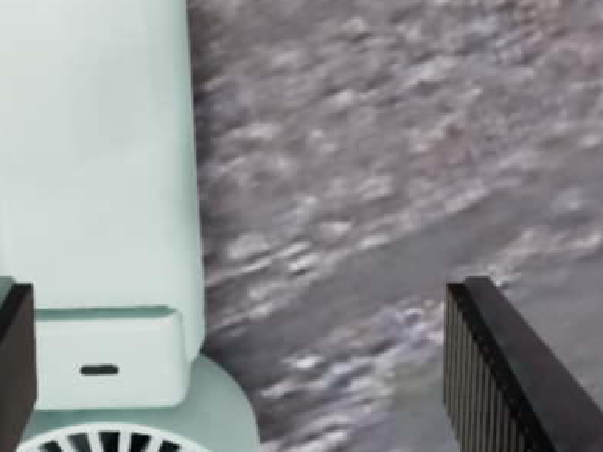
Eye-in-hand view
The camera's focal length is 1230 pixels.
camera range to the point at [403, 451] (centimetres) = 31.9
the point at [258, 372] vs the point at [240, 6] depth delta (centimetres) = 5.5
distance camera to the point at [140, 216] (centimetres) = 24.6
